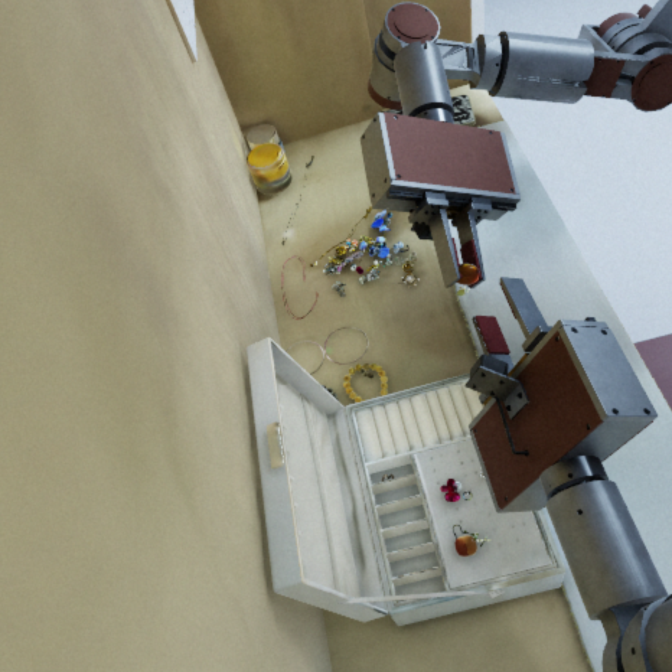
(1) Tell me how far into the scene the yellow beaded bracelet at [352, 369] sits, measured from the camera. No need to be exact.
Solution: It's 81 cm away.
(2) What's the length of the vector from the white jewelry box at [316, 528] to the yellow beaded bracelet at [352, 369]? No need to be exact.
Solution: Roughly 27 cm in a straight line.
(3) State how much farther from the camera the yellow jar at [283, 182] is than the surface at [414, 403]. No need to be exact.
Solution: The yellow jar at [283, 182] is farther by 33 cm.
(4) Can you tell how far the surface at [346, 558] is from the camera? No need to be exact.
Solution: Roughly 60 cm.
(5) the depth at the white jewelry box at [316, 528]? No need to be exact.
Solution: About 58 cm from the camera.
